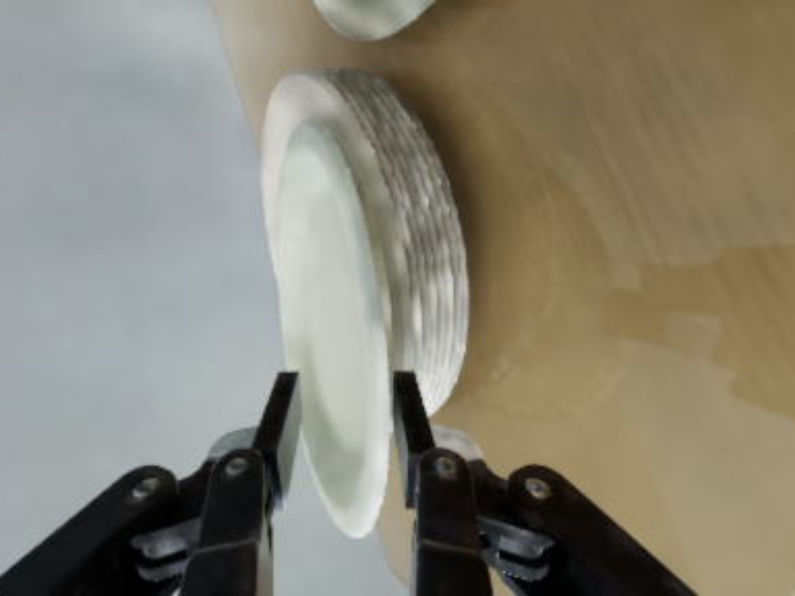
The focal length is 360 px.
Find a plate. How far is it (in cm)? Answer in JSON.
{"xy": [336, 253], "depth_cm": 19.8}
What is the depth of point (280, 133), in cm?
23.9
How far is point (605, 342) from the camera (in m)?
0.12
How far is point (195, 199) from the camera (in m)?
0.47
